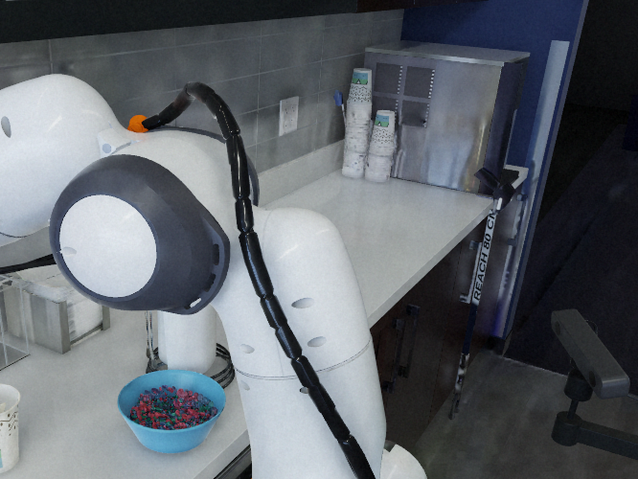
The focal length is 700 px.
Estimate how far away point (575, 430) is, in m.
0.921
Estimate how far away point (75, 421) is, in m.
1.181
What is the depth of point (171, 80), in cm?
171.0
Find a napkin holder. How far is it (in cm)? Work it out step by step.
Location: (46, 332)
Endpoints: (57, 352), (67, 303)
Size in the image = √((67 − 57)² + (352 − 303)²) = 50 px
Physical size ≈ 10.3 cm
Distance = focal length × physical size / size in the image = 700 × 10.3 / 50 = 144.2 cm
